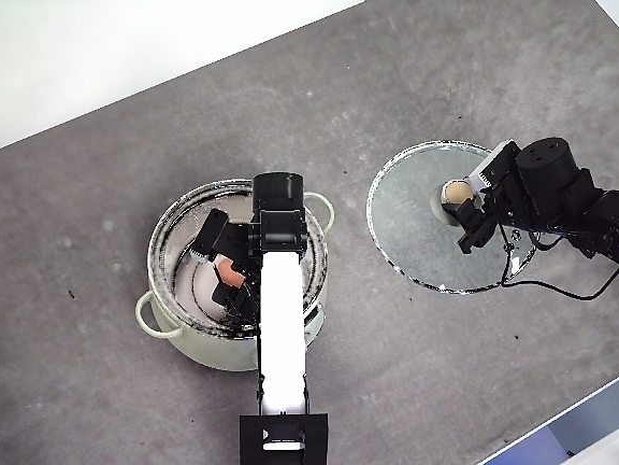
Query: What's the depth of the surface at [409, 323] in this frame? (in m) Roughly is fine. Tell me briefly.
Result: About 1.4 meters.
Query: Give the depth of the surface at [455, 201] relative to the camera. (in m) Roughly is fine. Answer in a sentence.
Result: Its depth is about 1.2 meters.
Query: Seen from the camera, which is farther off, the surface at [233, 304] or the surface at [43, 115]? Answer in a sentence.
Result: The farther one is the surface at [43, 115].
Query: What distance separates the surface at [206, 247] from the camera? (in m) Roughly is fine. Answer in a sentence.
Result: I'd estimate 1.1 meters.
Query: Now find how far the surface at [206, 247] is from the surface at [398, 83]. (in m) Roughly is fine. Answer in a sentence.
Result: My estimate is 0.6 meters.
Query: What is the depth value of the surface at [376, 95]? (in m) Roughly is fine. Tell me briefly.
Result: Maybe 1.5 meters.
